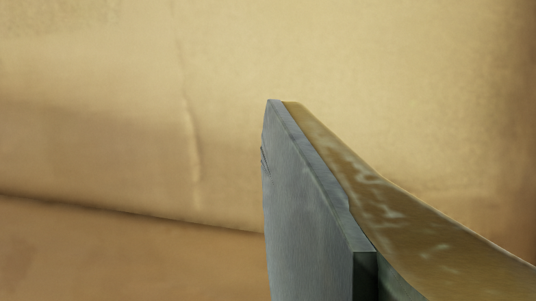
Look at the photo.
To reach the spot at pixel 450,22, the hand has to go right.
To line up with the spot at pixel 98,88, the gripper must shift left.
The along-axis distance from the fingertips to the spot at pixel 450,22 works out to 74 millimetres.
